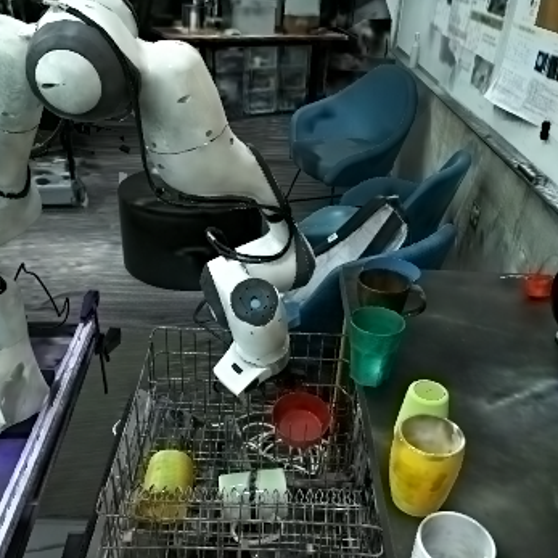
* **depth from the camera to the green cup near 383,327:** 1.0m.
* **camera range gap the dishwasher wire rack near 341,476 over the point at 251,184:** 0.3m.
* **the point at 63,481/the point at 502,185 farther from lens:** The point at 502,185.
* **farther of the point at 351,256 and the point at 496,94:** The point at 496,94.
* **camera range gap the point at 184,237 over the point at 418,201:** 0.6m.
